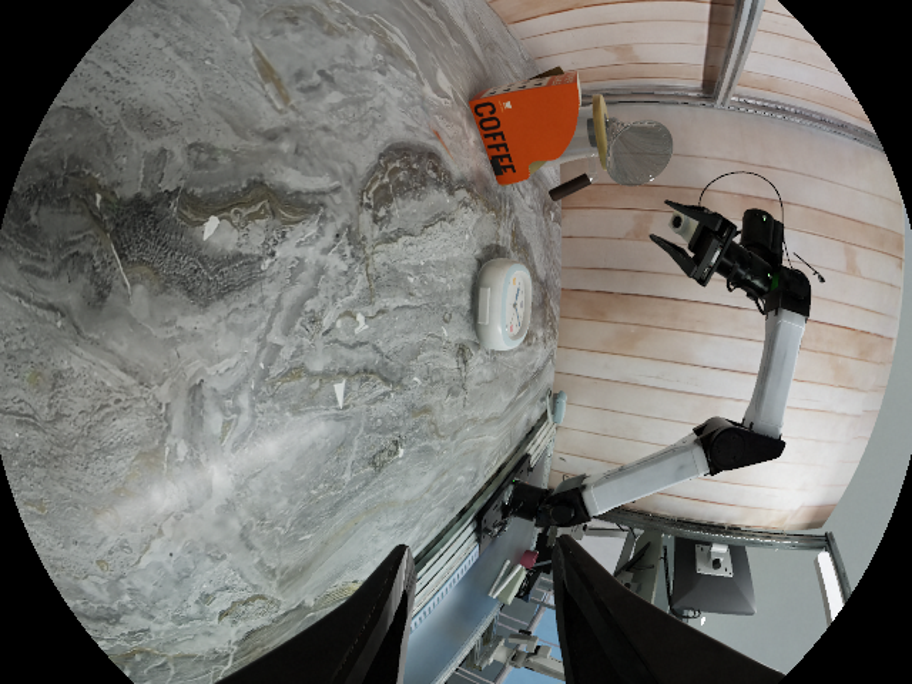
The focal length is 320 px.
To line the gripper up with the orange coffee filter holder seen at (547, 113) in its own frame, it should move 7.3 cm to the right and 24.1 cm up.
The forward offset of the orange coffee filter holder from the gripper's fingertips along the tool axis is 23.6 cm.
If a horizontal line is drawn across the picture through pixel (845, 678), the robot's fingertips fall above it.
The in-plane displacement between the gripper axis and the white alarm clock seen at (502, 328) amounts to 3.0 cm to the right and 1.9 cm up.
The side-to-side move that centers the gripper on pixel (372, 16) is 7.9 cm to the left.
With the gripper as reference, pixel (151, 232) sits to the left.
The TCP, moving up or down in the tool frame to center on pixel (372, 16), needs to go 29.4 cm up.
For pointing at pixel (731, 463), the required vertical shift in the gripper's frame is down.
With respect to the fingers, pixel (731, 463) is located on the right.
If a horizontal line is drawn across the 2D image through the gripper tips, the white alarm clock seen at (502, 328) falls above it.
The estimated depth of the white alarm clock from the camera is 33.1 cm.
